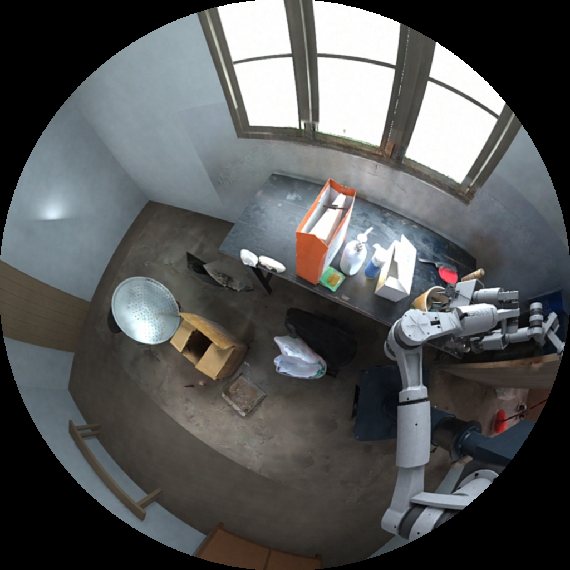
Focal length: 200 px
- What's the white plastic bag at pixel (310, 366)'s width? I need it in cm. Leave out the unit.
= 24
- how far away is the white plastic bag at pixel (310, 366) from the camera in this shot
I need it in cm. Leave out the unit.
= 98
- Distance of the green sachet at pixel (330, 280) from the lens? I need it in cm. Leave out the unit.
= 75
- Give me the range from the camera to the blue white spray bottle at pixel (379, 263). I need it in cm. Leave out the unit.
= 62
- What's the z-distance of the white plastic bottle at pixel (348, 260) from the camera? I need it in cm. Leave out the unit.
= 66
